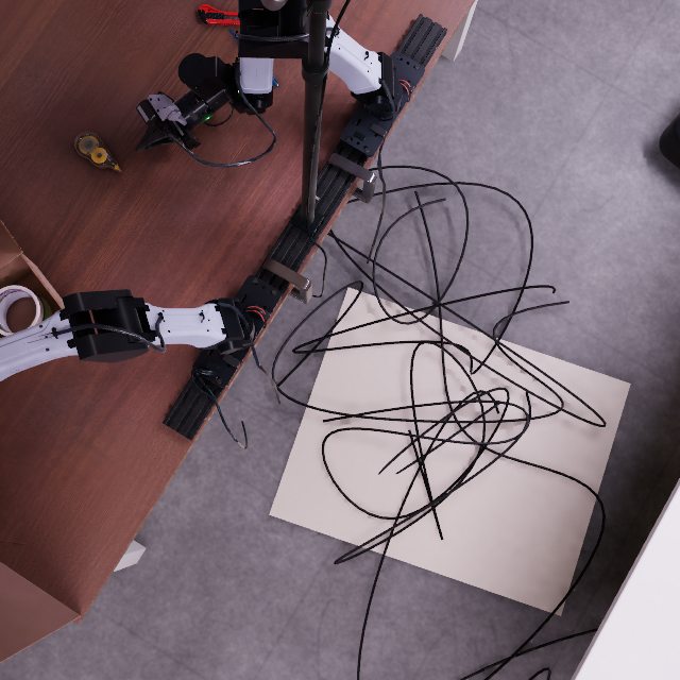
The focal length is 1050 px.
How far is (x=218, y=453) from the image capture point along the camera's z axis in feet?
8.52

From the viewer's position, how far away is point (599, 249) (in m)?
2.70

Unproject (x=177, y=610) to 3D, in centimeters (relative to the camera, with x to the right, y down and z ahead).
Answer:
(-39.1, 65.3, 253.9)

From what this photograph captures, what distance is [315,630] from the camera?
8.334 feet

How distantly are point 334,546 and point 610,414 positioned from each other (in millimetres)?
762

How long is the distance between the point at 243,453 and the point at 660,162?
1.31 meters

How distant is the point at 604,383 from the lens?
8.656 feet

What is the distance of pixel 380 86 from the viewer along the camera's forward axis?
1.77 metres

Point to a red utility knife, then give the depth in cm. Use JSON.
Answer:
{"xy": [231, 17], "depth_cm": 197.9}

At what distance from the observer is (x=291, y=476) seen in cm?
258.2

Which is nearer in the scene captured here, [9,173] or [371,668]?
[9,173]

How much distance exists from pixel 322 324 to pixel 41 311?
951mm

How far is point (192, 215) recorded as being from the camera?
192.7 cm

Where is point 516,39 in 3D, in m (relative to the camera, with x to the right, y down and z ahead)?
(0.468, -0.794, 2.781)

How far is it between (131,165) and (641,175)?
1419 millimetres

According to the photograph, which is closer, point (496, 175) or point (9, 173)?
point (9, 173)

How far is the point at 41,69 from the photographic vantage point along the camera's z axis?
6.431 ft
